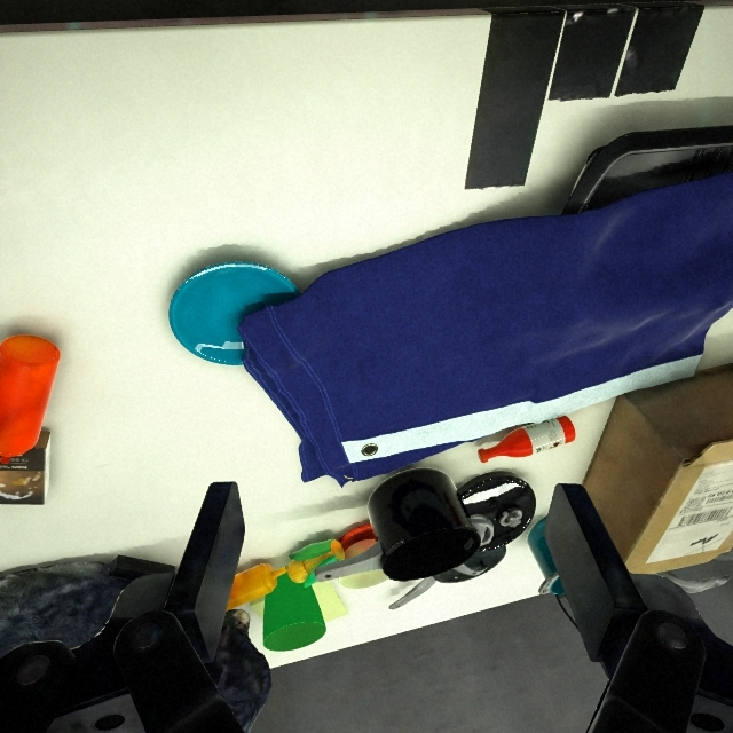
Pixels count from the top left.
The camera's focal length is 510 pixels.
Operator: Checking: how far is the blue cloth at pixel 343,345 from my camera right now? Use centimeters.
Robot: ~42.7 cm
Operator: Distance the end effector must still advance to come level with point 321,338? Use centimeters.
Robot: ~24.4 cm
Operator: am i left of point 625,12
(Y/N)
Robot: Y
